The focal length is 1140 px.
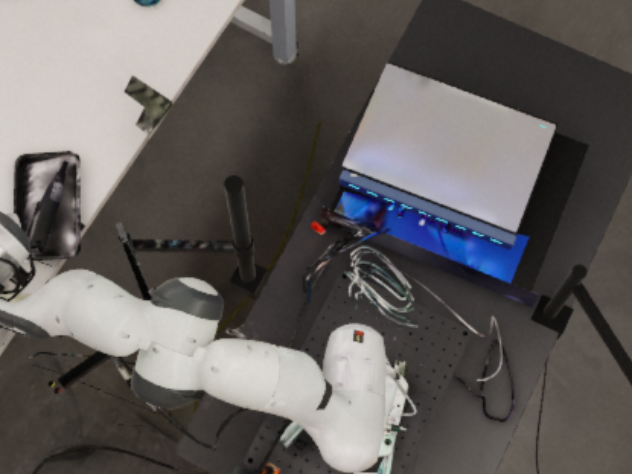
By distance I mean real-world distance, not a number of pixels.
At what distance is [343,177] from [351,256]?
169 millimetres

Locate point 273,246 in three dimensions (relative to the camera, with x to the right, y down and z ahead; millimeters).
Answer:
(-121, 26, 3239)

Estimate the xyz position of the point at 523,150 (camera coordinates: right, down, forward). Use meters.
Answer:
(0.433, -0.182, 2.387)

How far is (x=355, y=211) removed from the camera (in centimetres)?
238.0

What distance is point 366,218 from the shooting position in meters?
2.374

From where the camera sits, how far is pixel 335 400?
1.874m

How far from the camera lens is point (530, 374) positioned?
2.357 m

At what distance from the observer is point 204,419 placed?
2.328m

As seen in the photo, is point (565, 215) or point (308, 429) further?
point (565, 215)

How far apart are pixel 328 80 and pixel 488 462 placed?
4.854 ft

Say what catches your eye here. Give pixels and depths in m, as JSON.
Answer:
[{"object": "laptop", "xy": [430, 121], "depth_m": 2.410}]

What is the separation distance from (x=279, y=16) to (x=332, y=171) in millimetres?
744

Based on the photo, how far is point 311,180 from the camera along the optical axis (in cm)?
330.5

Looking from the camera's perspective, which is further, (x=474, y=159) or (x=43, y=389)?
(x=43, y=389)

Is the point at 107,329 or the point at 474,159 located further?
the point at 474,159

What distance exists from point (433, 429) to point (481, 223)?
431mm

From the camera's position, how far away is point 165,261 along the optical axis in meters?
3.224

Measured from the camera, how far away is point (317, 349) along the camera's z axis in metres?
2.363
